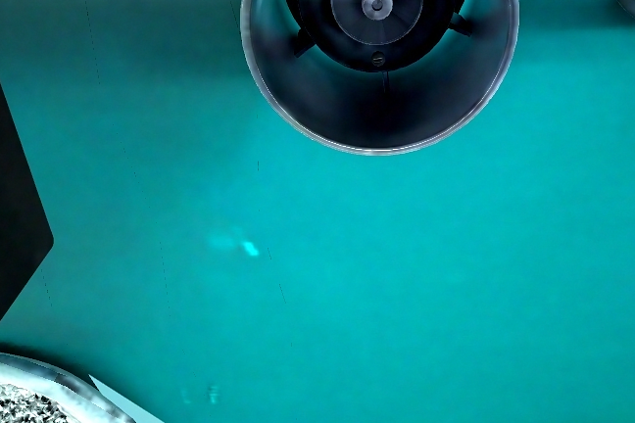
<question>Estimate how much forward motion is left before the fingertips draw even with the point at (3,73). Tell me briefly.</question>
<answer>107 mm forward.</answer>
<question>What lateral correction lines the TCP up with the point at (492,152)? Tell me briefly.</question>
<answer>39 mm to the right, approximately.</answer>
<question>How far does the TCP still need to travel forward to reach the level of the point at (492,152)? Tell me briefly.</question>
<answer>108 mm or so.</answer>
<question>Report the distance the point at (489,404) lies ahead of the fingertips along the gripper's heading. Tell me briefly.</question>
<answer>Around 109 mm forward.</answer>
